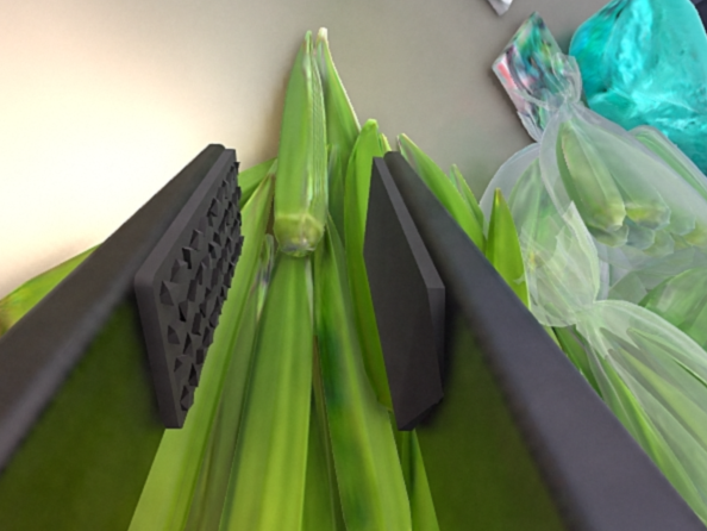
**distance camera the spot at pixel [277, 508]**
11.4 centimeters

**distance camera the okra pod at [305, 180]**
15.9 centimeters

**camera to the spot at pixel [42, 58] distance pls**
14.3 centimeters

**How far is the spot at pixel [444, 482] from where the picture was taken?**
4.5 centimeters

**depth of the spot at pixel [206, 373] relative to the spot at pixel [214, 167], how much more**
5.5 centimeters

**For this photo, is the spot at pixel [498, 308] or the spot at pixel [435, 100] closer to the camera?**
the spot at pixel [498, 308]

